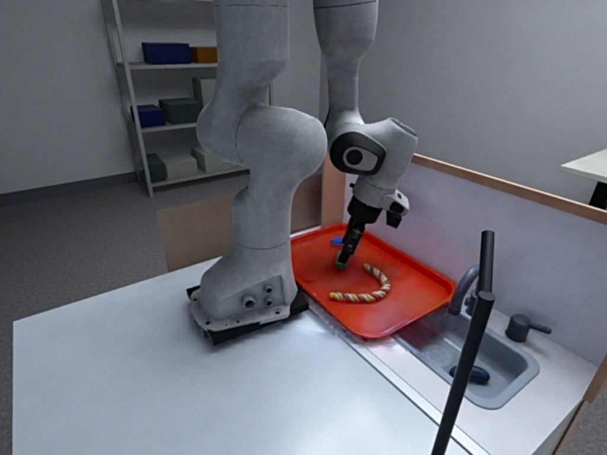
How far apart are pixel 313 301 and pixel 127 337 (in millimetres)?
376

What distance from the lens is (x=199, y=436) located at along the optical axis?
1.757 feet

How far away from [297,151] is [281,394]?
0.391 metres

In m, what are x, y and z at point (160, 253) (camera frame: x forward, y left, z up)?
(2.348, 0.909, -0.168)

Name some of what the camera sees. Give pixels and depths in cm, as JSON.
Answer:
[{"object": "tap handle", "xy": [514, 328], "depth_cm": 69.8}]

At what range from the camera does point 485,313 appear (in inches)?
12.93

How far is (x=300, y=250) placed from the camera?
97.6cm

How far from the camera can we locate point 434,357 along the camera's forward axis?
74.2cm

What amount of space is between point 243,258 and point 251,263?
0.018 meters

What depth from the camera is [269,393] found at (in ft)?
1.977

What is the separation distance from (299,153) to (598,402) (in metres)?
1.662

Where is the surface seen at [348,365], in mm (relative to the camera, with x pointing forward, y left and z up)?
(655, -81, -246)

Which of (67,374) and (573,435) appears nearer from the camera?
(67,374)

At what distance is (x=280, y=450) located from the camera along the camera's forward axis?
20.46 inches

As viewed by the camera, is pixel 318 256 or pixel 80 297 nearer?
pixel 318 256

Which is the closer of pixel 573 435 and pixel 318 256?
pixel 318 256

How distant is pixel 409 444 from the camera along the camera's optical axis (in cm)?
53.1

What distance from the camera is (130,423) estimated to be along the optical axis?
552 millimetres
